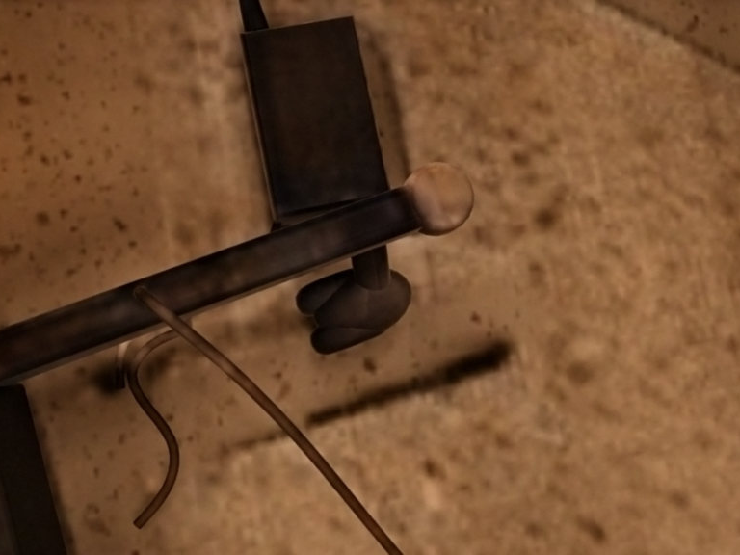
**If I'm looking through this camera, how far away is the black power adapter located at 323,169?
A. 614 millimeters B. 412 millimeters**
B

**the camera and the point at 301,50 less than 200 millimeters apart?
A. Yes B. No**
B

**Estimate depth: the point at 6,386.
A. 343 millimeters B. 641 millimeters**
A

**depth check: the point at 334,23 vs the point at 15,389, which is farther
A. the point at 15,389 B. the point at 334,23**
B

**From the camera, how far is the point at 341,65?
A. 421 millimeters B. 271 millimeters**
A

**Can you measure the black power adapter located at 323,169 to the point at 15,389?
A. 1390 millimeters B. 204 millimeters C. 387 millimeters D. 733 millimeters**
B

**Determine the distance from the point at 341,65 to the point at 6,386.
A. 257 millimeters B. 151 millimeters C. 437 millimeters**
A

